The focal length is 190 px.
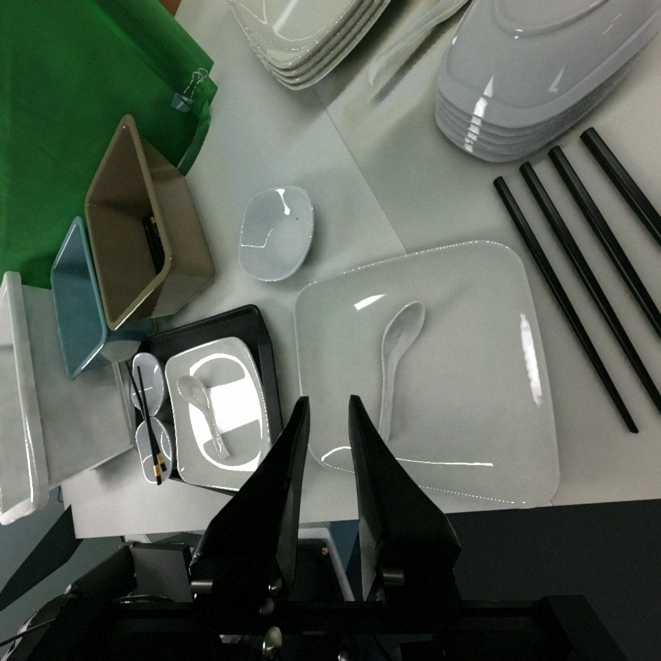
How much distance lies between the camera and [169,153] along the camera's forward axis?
0.395 metres

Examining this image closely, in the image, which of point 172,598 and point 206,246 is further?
point 172,598

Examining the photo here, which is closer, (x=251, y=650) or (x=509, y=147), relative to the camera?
(x=251, y=650)

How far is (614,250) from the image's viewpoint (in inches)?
5.91

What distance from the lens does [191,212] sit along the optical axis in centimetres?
35.8

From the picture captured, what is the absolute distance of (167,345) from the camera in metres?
0.421

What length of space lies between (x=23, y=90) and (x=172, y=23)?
0.774 ft

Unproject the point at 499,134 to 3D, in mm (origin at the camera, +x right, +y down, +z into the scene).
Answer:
(141, -163, 160)

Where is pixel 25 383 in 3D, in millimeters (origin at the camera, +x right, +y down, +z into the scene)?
(-611, 107, 386)

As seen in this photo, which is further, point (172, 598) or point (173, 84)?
point (172, 598)

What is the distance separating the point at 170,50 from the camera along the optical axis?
30.0 cm

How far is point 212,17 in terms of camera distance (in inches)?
14.26

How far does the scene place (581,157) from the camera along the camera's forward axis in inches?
6.37

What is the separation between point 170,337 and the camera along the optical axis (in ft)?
1.367

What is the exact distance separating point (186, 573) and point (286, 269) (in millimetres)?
623

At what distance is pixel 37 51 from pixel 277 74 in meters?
0.325

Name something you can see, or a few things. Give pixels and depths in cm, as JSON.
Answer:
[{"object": "brown bin", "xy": [133, 168], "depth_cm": 36.6}, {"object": "white spoon", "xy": [392, 346], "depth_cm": 21.4}, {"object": "chopstick", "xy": [582, 336], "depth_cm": 15.8}, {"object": "dish", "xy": [439, 120], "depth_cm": 19.4}]

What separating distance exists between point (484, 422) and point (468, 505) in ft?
0.300
